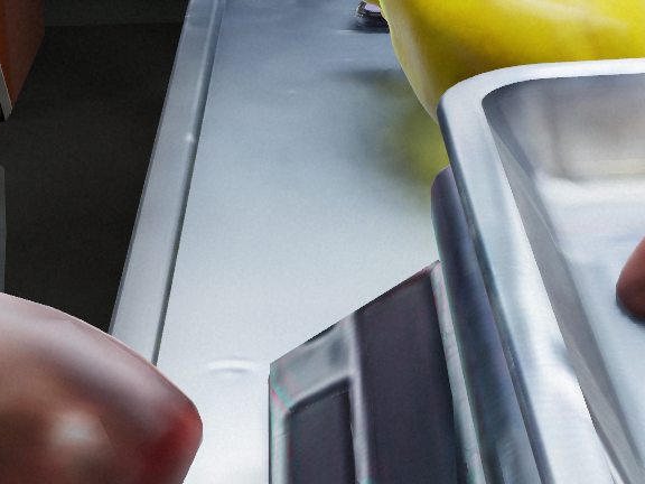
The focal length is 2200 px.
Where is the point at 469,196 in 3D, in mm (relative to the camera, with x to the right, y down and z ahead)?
(44, -13, 654)

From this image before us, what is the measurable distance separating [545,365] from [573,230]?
180mm

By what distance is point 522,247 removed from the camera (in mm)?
615

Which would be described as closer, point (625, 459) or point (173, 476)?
point (173, 476)

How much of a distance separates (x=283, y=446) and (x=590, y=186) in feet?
0.449

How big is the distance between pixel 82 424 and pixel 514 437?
0.824 ft

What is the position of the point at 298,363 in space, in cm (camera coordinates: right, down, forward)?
(-0.9, 4.3, 78.5)

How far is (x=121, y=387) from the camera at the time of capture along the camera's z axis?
1.206ft

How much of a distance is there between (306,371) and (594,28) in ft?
1.031

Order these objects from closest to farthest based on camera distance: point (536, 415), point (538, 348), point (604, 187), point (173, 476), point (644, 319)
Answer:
point (173, 476) → point (536, 415) → point (538, 348) → point (644, 319) → point (604, 187)

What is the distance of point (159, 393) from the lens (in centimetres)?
37.1

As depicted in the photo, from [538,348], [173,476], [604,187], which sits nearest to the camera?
[173,476]

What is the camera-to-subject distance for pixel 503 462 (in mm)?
585

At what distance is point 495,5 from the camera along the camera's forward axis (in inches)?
40.90

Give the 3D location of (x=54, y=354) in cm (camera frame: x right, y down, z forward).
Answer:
(-4.5, 1.9, 37.2)

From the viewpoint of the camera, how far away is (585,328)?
63.1 centimetres

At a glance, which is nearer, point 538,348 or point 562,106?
point 538,348

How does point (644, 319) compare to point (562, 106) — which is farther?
point (562, 106)

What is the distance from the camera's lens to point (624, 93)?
758mm

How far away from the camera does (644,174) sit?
2.471 feet

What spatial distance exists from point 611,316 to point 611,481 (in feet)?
0.554

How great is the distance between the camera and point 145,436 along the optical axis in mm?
360

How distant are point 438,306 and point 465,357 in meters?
0.091
